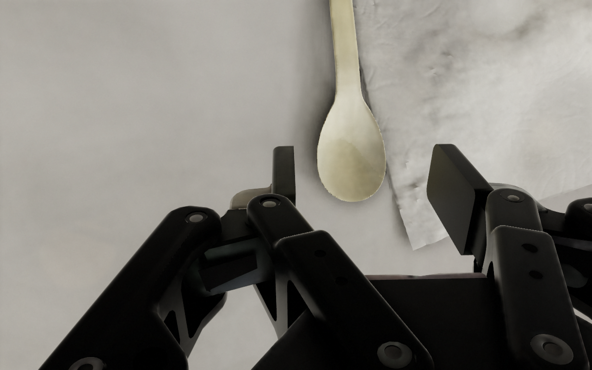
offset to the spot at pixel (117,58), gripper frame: 4.1 inches to the left, 0.9 inches up, 3.0 inches forward
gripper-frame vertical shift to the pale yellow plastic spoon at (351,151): 0.9 inches down
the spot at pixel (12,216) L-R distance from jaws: 6.1 inches to the left
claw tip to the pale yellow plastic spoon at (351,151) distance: 2.7 inches
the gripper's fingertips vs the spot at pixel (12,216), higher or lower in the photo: higher
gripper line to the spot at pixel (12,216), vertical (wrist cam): 1.7 inches down
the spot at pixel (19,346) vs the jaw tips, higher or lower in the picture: lower
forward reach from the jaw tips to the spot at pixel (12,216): 1.6 inches
